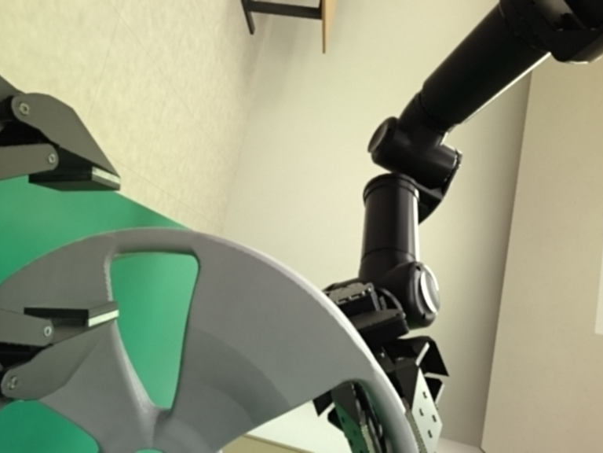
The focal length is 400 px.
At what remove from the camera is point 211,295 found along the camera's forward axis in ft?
0.691

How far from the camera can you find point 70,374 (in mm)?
118

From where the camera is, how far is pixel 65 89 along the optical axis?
1.534 metres

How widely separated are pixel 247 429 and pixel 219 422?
17 millimetres

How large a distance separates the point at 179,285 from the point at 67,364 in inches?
29.11

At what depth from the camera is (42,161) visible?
107mm

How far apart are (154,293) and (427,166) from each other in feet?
1.669

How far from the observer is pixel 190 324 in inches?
8.28

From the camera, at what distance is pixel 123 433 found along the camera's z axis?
223 millimetres

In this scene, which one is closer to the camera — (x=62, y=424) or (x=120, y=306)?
(x=62, y=424)

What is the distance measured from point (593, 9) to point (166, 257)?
0.678 m

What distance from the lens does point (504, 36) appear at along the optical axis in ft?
1.533

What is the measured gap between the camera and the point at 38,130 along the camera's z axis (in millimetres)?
105

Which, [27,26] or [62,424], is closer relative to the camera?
[62,424]

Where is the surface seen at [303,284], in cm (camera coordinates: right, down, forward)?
(0.1, 3.0, 20.9)

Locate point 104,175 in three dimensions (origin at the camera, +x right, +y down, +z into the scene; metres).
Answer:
(-0.073, -0.019, 0.146)

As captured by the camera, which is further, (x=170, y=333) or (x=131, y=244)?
(x=170, y=333)

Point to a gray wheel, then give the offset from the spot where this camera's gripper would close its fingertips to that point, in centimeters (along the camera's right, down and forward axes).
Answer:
(262,355), offset (6.5, 5.8, 4.7)
